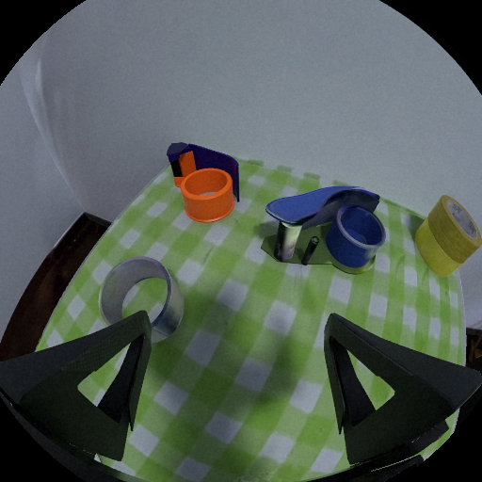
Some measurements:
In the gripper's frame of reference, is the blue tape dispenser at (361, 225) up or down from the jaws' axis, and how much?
0.006 meters up.
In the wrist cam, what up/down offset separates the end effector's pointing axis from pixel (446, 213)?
0.048 meters up.
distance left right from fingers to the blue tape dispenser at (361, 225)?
0.171 meters right.
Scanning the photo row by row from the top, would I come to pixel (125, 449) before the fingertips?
No.
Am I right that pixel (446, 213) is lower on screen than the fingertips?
No.
